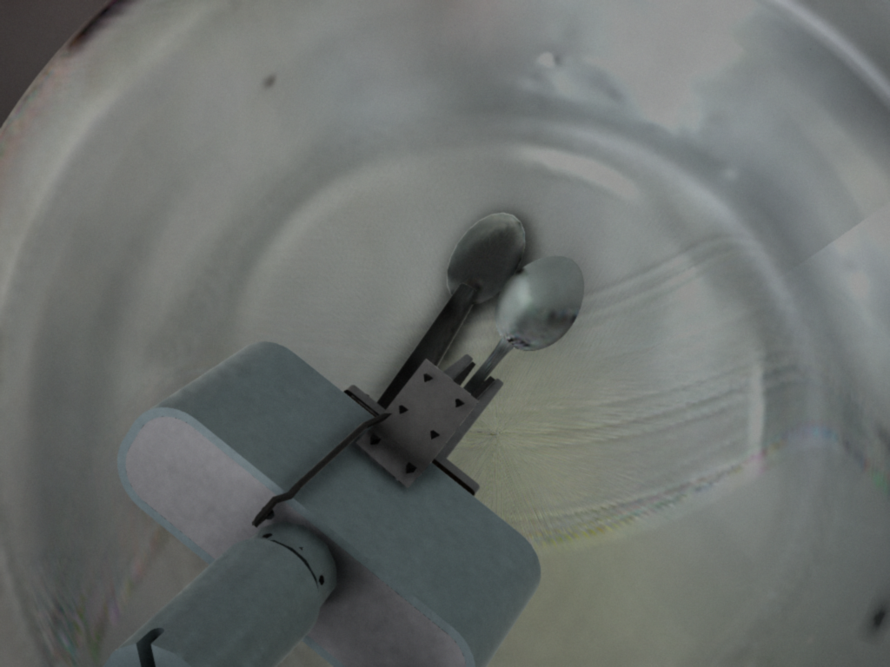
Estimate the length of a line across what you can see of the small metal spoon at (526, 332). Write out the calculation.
Actual span ≈ 3.1 cm
Edge pixels: (496, 302), (543, 349)
Span in pixels = √((543 − 496)² + (349 − 302)²) = 66 px
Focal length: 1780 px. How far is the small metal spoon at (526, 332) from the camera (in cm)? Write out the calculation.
Distance = focal length × actual span ÷ span in pixels = 1780 × 3.1 ÷ 66 = 83.6 cm
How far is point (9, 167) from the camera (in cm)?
77.5
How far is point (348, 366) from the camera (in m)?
0.880
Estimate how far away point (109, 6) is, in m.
0.786
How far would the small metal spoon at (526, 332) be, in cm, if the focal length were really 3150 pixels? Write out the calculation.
Distance = focal length × actual span ÷ span in pixels = 3150 × 3.1 ÷ 66 = 148.0 cm
